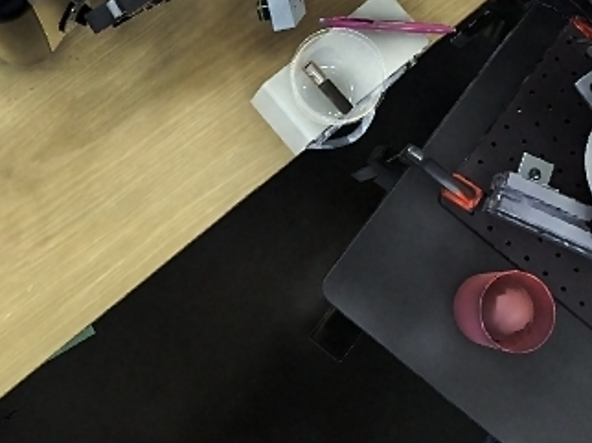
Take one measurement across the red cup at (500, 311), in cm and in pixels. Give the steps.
Actual size ≈ 10.1 cm
Edge pixels: (454, 311), (555, 311)
Size in the image = 555 - 454 = 101 px
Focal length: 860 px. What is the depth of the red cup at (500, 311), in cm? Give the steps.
Distance = focal length · actual size / size in the image = 860 · 10.1 / 101 = 86.0 cm
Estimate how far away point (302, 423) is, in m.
1.585
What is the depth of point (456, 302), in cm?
90.4
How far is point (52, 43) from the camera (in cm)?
86.1
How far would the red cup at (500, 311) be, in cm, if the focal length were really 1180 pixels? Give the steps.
Distance = focal length · actual size / size in the image = 1180 · 10.1 / 101 = 118.0 cm
